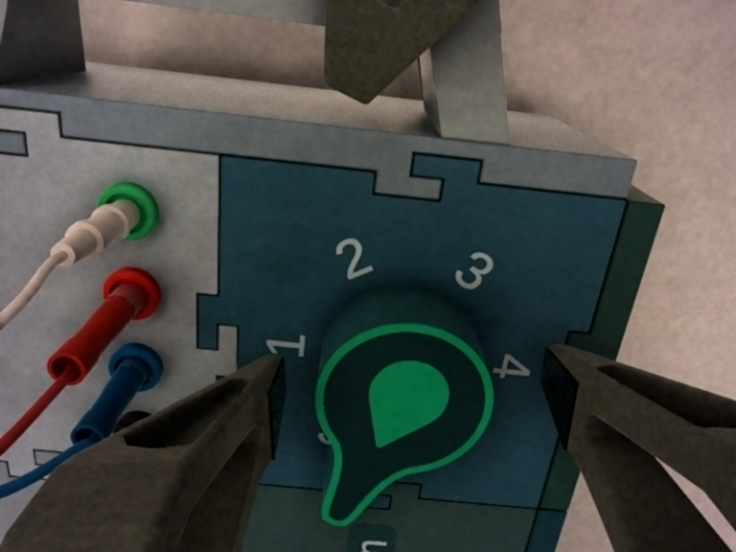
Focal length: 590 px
Operator: how much distance between gripper fingers and the surface at x=125, y=357
(in centimeters) Return JSON.
Robot: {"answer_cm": 7.9}
Operator: How far does the TCP still need to travel forward to reach the level of the surface at x=321, y=437, in centimeters? Return JSON.
Robot: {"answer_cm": 1.4}
Operator: How far is the surface at x=321, y=437 from the tool's pointing line, up or down, in the wrist camera image, in centimeters? Return JSON. Use signs: + is down.
Robot: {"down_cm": 3.0}
Operator: By how much should the gripper move forward to bring its tips level with the surface at x=266, y=348, in centimeters? Return JSON.
Robot: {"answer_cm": 1.5}
